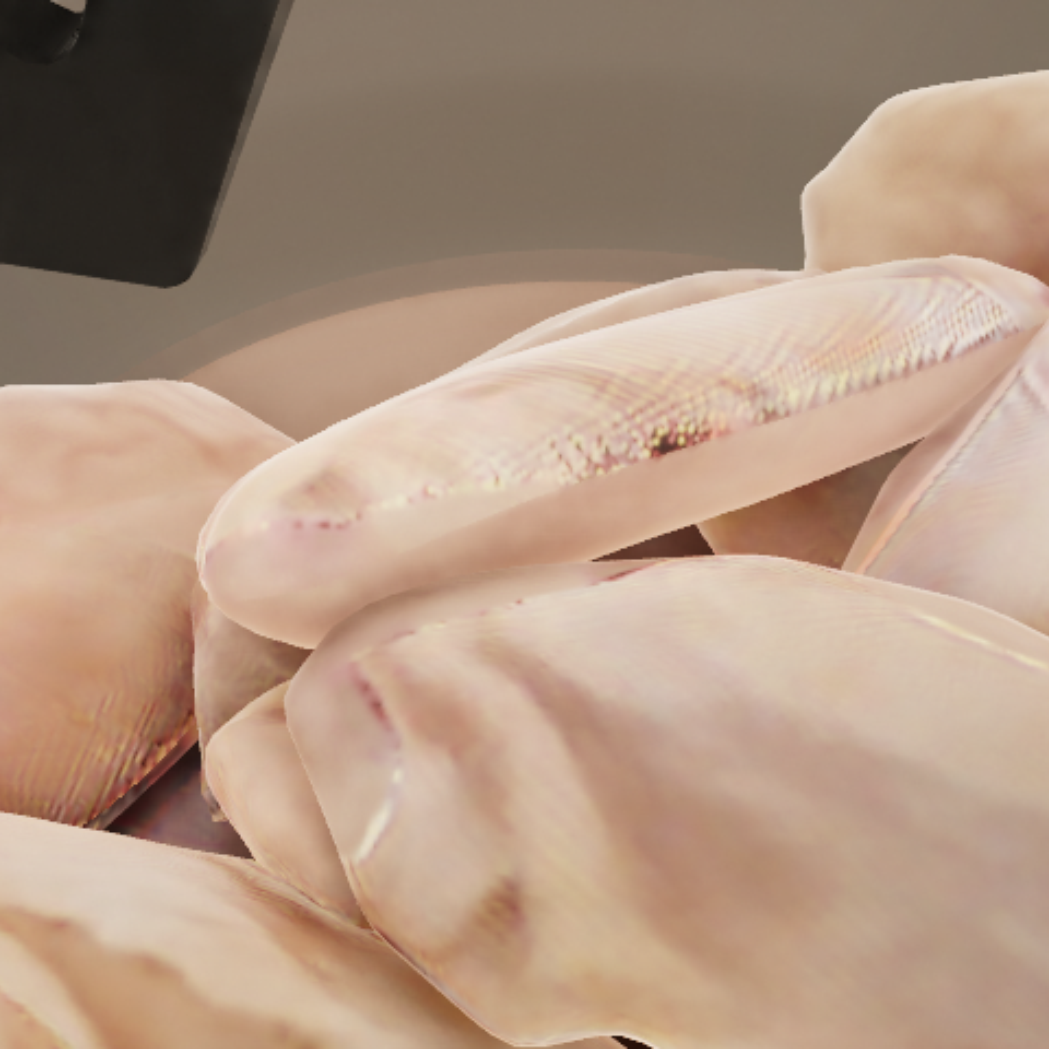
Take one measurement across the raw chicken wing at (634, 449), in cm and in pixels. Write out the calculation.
True size ≈ 1.9 cm
Edges: (596, 330), (662, 535)
Size in pixels = √((662 - 596)² + (535 - 330)²) = 215 px
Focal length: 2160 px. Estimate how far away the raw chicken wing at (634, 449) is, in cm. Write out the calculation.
Distance = focal length × true size / size in pixels = 2160 × 1.9 / 215 = 19.1 cm
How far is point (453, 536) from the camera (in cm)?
17.0
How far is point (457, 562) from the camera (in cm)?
17.3
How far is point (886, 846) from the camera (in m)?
0.15
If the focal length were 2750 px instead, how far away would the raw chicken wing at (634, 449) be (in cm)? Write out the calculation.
Distance = focal length × true size / size in pixels = 2750 × 1.9 / 215 = 24.3 cm
